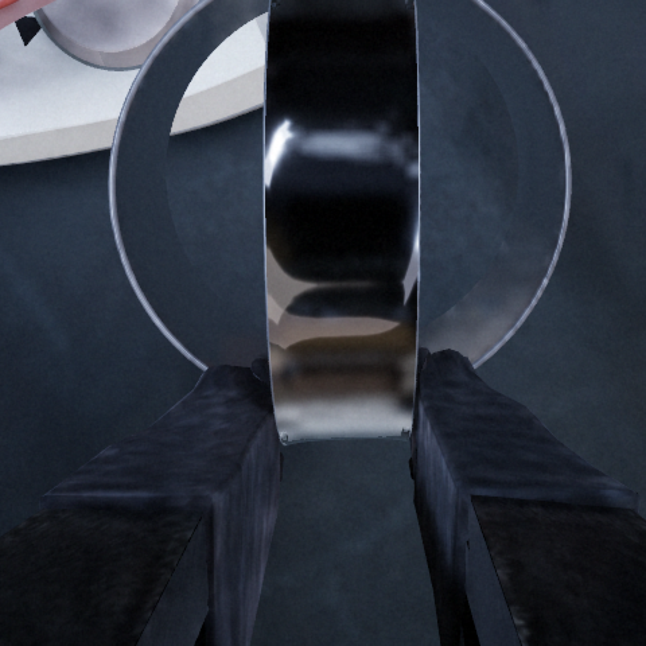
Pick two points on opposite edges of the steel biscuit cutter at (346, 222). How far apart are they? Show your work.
Real size: about 5.6 cm
Edges: (112, 222), (567, 222)
Size in the image = 567 - 112 = 455 px
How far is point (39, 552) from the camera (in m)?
0.069
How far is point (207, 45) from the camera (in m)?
0.142
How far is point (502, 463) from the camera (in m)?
0.076
